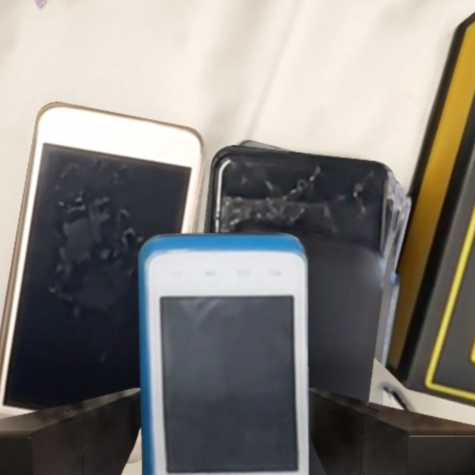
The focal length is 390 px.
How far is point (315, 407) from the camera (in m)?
0.133
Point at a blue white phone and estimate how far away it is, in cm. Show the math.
Pixel: (195, 386)
Edges: (140, 362), (307, 362)
Span in pixels = 307 - 140 = 167 px
Real span ≈ 6.1 cm
Depth = focal length × real span / span in pixels = 390 × 6.1 / 167 = 14.2 cm
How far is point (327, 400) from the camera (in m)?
0.123
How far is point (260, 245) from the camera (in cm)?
14.0
